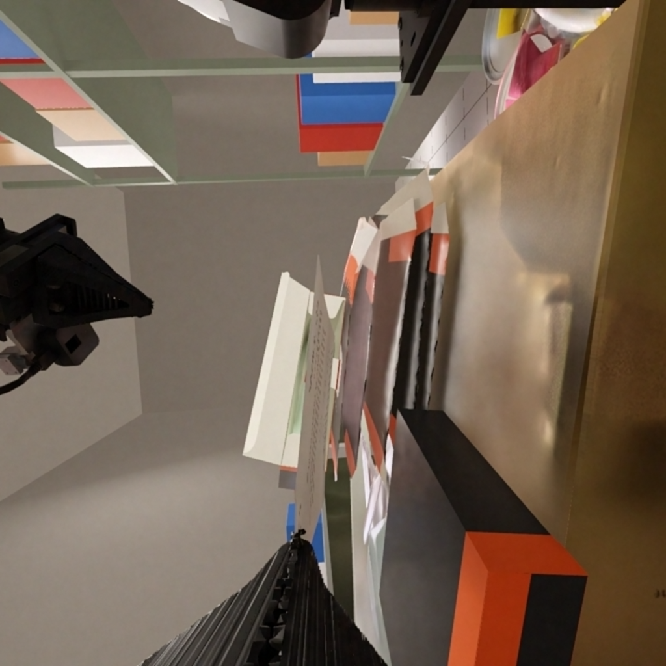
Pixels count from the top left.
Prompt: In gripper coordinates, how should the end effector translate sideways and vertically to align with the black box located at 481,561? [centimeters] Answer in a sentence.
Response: It's 7.0 centimetres to the right and 3.0 centimetres down in the gripper's frame.

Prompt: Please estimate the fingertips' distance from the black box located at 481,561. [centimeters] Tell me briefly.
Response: 8.3 centimetres, roughly.

